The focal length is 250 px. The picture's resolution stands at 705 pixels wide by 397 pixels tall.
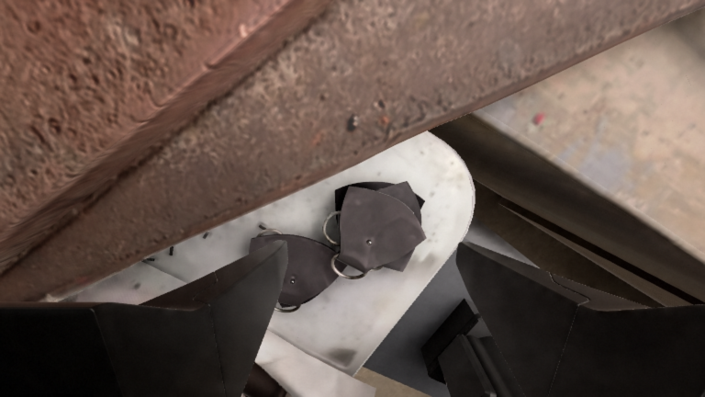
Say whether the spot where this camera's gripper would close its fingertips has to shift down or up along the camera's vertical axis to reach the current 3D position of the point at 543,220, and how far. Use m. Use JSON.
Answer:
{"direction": "down", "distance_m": 0.041}

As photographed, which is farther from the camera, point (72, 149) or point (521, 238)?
point (521, 238)

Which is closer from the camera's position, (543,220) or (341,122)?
(341,122)

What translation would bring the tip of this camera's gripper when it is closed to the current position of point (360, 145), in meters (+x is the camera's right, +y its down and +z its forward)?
(-0.005, -0.049, 0.013)

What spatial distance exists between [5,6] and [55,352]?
12.0 cm

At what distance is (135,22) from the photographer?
84mm

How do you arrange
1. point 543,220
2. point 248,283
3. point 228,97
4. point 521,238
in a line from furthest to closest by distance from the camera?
point 521,238 > point 543,220 > point 228,97 > point 248,283

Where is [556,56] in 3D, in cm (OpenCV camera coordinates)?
(9.1, -6.3, 11.2)

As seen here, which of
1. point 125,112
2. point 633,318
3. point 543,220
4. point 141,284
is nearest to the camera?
point 633,318

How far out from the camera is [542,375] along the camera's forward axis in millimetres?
66

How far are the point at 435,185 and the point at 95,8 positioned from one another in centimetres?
16.9

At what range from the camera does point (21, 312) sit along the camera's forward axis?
0.032 metres

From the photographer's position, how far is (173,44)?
86mm

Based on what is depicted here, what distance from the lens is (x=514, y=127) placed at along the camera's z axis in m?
0.137

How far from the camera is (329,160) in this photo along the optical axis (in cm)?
12.4

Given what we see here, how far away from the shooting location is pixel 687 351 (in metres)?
0.040

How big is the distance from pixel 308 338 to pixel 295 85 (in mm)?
186

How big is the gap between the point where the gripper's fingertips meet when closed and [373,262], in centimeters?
5.4

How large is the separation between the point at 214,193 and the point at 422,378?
0.741ft

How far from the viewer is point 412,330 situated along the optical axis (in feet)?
0.669

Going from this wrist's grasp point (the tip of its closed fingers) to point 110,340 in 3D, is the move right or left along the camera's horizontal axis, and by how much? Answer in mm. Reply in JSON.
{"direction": "left", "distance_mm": 42}

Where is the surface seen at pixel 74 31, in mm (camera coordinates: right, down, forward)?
(-93, -56, 85)

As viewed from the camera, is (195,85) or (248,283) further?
(195,85)

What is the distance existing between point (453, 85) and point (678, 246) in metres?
0.188

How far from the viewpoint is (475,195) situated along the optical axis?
37.70 inches

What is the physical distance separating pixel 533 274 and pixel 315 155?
9.6cm

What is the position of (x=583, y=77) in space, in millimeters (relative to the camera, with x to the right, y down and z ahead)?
(119, -62, 131)
